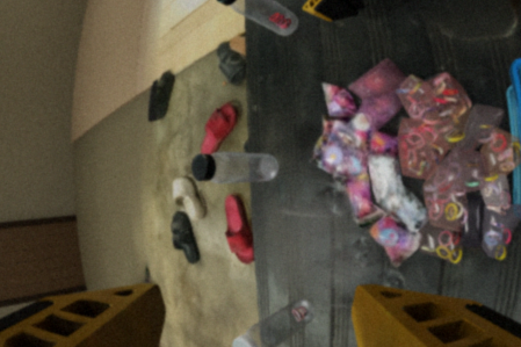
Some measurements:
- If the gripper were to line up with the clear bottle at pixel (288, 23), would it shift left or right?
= right
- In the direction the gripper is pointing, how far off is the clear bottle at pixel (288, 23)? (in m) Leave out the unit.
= 0.411
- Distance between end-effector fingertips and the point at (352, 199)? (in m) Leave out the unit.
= 0.310
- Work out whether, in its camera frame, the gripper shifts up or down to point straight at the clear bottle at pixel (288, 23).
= up
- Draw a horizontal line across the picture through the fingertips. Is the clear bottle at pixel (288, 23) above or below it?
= above
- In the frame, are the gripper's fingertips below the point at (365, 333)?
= no
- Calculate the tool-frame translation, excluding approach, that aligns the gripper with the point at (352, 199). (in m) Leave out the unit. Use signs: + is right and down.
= [0.116, 0.088]
